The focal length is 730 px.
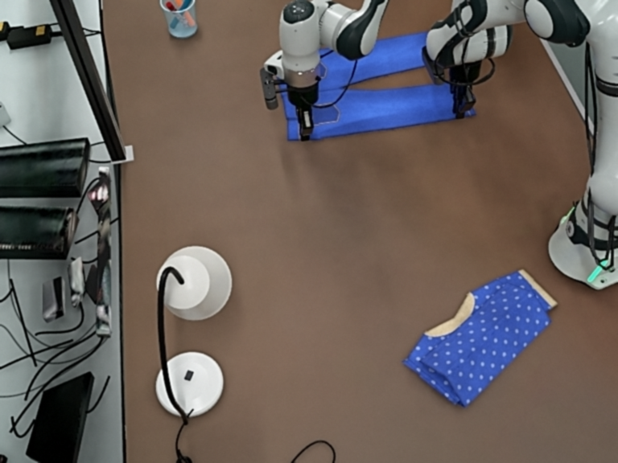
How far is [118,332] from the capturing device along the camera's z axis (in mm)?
1554

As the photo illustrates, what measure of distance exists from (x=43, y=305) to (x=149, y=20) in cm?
92.9

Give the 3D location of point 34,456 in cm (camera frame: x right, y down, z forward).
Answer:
(-52.0, 42.7, 138.3)

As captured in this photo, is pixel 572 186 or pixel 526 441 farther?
pixel 572 186

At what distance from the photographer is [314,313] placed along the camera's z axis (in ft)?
5.153

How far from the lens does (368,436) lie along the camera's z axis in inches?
56.11

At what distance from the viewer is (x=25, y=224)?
64.84 inches

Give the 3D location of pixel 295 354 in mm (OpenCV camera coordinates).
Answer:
(-28, 255, 1520)

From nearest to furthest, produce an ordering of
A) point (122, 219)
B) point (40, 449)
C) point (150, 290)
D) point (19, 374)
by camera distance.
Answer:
point (40, 449)
point (19, 374)
point (150, 290)
point (122, 219)

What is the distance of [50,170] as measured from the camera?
1730 mm

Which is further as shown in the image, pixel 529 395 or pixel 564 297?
pixel 564 297

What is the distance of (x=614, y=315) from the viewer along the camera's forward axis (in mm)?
1560

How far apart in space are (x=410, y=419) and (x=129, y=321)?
62.4 cm

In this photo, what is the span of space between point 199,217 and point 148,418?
485 millimetres

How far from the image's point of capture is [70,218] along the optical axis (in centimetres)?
165.6

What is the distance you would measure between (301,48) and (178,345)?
0.686m

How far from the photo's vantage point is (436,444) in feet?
4.640
